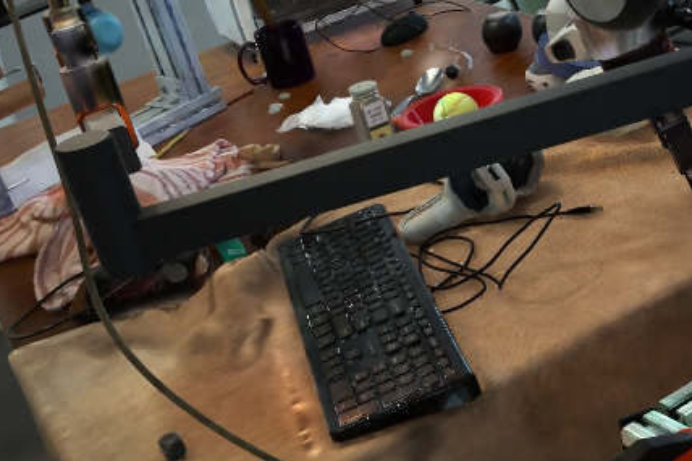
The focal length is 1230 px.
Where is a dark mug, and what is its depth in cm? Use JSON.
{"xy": [290, 42], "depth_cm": 204.5}
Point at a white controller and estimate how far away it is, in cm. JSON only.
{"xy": [450, 212], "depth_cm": 140.6}
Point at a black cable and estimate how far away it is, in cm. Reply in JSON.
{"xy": [500, 287], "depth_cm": 124.6}
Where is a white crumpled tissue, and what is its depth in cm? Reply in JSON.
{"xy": [312, 120], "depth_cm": 184.3}
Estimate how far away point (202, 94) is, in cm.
201.5
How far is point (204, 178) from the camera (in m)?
1.721
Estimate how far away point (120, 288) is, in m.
1.377
